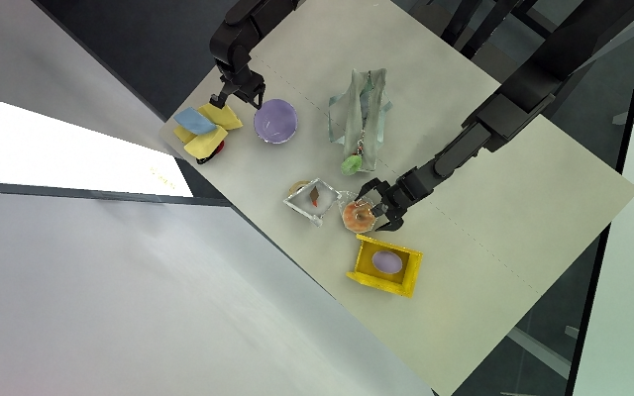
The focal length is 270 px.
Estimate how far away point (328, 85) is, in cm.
84.5
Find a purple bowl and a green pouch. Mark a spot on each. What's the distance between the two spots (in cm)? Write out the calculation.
Purple bowl: at (270, 119), depth: about 84.4 cm
Green pouch: at (359, 149), depth: about 65.5 cm
Difference across the image: about 27.7 cm
Depth difference = 84.4 - 65.5 = 18.9 cm
Total distance = sqrt(difference across the image^2 + depth difference^2) = sqrt(27.7^2 + 18.9^2) = 33.5 cm
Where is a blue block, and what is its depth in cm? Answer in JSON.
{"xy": [201, 127], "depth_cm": 75.0}
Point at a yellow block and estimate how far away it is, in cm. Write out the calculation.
Pixel: (206, 145)
Edges: (192, 155), (221, 126)
Span in the image = sqrt((221 - 192)^2 + (155 - 126)^2) = 41 px
True span: about 12.3 cm
Depth = focal length * true span / span in the image = 270 * 12.3 / 41 = 81.0 cm
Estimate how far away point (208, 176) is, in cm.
86.3
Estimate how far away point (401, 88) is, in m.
0.825
